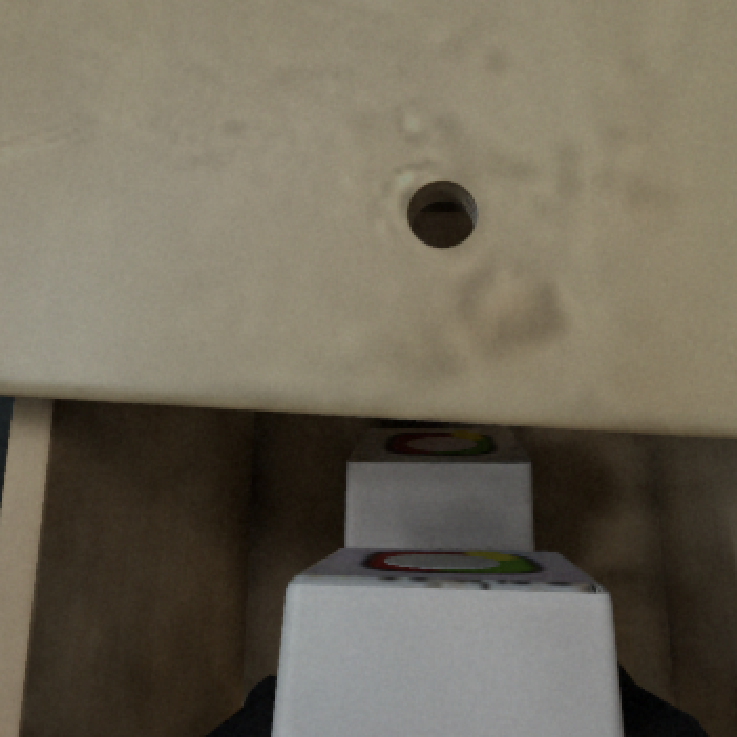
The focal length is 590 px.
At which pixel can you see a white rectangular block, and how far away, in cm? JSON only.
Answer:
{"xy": [427, 658], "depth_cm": 7.4}

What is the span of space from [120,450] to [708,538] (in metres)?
0.111

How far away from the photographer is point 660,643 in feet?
0.518

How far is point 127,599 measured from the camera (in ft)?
0.360

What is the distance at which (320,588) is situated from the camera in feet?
0.253

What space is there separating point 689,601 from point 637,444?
0.111 ft

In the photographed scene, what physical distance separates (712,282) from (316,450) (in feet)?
0.387

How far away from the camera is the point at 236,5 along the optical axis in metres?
0.070

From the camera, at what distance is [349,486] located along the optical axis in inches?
4.99

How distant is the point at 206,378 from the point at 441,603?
0.036 m

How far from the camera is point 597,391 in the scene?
0.213 feet

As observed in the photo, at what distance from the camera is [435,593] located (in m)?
0.075

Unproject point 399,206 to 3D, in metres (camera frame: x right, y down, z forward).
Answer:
(0.004, -0.020, 0.067)

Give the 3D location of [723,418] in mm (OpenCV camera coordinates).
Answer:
(38, 4, 63)

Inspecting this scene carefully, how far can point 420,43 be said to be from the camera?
2.62 inches
